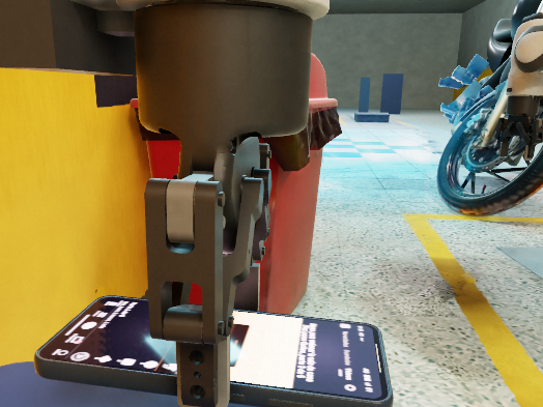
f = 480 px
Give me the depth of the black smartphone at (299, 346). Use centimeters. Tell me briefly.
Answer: Estimated at 24 cm.
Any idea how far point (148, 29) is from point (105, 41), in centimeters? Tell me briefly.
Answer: Estimated: 4 cm.
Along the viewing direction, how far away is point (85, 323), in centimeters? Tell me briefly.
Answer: Looks like 25 cm.
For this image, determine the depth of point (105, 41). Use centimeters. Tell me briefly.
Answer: It's roughly 22 cm from the lens.
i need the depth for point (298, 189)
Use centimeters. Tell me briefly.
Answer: I'd say 95 cm.
